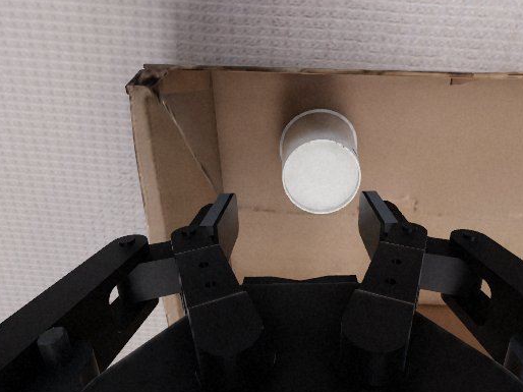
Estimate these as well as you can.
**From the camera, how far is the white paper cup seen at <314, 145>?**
about 0.210m

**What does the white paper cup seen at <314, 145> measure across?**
about 0.050m

